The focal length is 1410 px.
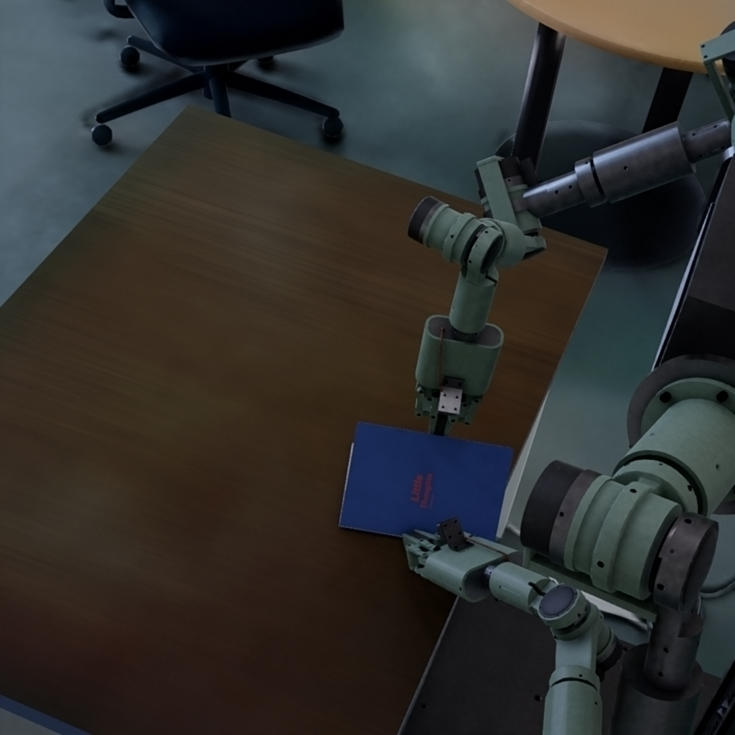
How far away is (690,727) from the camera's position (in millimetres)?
1267

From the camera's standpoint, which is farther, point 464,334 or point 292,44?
point 292,44

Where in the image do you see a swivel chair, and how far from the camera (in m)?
(255, 27), 3.423 m

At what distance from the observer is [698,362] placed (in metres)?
1.344

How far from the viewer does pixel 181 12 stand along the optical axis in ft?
11.100

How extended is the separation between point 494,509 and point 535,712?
479mm

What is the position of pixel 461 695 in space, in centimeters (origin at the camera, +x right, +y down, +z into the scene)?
(15.0, 52.2, 223.9)

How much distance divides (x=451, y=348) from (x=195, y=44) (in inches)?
71.76

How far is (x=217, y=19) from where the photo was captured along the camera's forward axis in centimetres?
339.8

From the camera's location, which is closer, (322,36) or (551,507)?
(551,507)

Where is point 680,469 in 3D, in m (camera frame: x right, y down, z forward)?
(0.279, 0.091, 1.258)

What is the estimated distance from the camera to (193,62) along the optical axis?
3382 millimetres

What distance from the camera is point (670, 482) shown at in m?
1.229

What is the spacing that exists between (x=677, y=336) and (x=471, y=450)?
1.776 ft

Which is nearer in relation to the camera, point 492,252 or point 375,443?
point 492,252

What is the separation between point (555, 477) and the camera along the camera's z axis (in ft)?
4.000

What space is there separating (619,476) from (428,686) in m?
1.080

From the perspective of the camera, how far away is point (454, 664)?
228.0 cm
